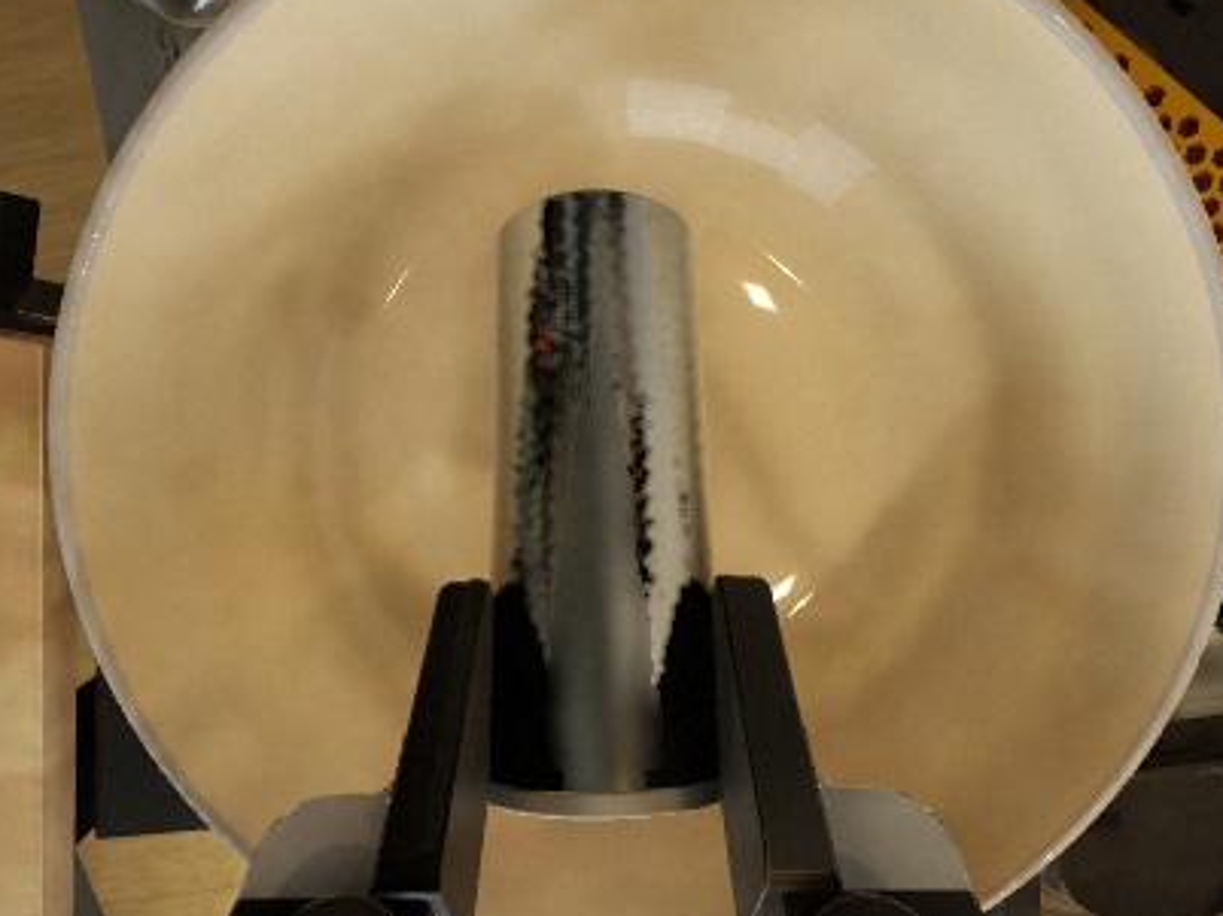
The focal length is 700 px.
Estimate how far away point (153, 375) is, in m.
0.116
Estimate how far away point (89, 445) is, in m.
0.108
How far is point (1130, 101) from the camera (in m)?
0.089
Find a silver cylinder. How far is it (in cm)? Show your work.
Pixel: (606, 561)
Endpoints: (605, 188), (605, 818)
Size in pixels = 818 - 188 = 630 px
True size ~ 8.1 cm
Distance from the camera = focal length * true size / size in pixels = 700 * 8.1 / 630 = 9.0 cm
